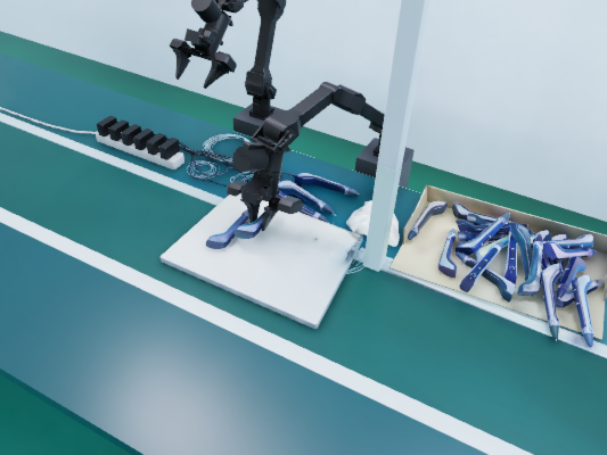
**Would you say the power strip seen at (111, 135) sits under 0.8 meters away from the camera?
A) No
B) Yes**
A) No

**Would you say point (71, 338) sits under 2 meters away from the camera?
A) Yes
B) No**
A) Yes

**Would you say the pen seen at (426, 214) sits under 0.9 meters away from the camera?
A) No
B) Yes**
A) No

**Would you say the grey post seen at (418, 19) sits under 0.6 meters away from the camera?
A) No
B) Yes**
A) No

